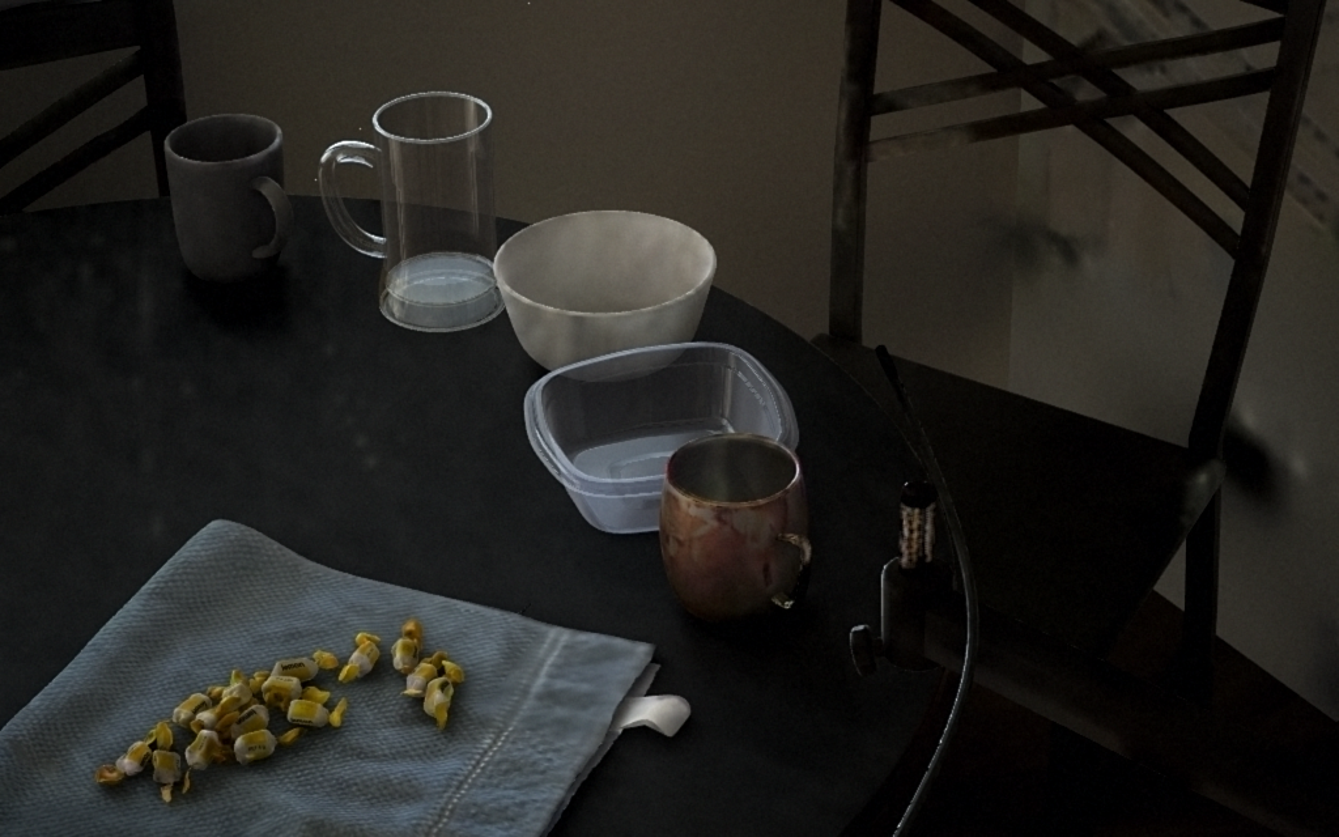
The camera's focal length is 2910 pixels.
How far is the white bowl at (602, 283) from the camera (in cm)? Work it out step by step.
Physical size ≈ 15.7 cm
Edge pixels: (504, 304), (716, 259)
Apparent size = sqrt((716 - 504)^2 + (304 - 259)^2) = 217 px
Distance = focal length * physical size / apparent size = 2910 * 15.7 / 217 = 210.5 cm
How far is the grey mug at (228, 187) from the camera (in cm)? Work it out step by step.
Physical size ≈ 13.1 cm
Edge pixels: (219, 115), (241, 282)
Apparent size = sqrt((241 - 219)^2 + (282 - 115)^2) = 168 px
Distance = focal length * physical size / apparent size = 2910 * 13.1 / 168 = 226.9 cm
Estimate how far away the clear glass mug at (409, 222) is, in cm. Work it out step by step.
Physical size ≈ 17.1 cm
Edge pixels: (402, 97), (416, 329)
Apparent size = sqrt((416 - 402)^2 + (329 - 97)^2) = 232 px
Distance = focal length * physical size / apparent size = 2910 * 17.1 / 232 = 214.5 cm
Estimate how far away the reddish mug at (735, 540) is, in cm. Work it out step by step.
Physical size ≈ 12.2 cm
Edge pixels: (726, 433), (742, 624)
Apparent size = sqrt((742 - 726)^2 + (624 - 433)^2) = 192 px
Distance = focal length * physical size / apparent size = 2910 * 12.2 / 192 = 184.9 cm
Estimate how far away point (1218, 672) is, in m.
3.032
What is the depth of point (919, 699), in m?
1.758
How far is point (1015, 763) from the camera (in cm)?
290.5
